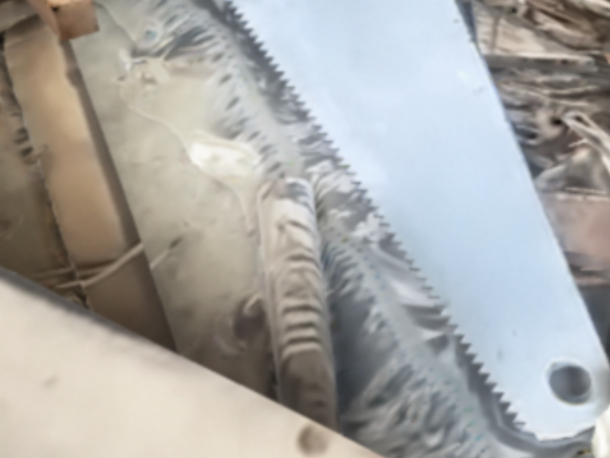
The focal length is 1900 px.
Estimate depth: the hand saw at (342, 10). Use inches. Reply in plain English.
Roughly 23.6 inches.
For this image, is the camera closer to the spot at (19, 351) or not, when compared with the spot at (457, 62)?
Yes
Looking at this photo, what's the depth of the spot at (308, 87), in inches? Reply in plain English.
22.8 inches.
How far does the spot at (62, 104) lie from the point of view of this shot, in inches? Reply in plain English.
The depth is 23.4 inches.
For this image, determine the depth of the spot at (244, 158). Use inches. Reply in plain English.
About 23.0 inches from the camera.
